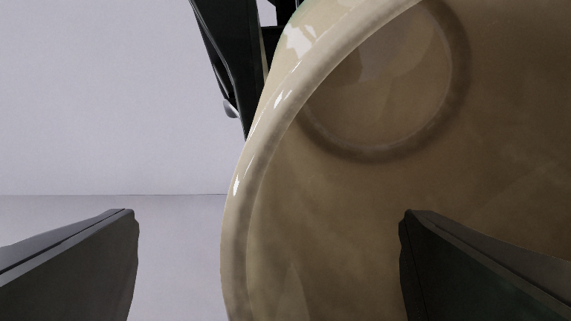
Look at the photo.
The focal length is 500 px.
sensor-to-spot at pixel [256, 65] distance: 15.8 centimetres
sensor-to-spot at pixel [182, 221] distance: 85.6 centimetres
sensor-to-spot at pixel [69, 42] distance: 77.5 centimetres
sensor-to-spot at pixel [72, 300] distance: 7.8 centimetres
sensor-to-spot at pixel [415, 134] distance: 20.0 centimetres
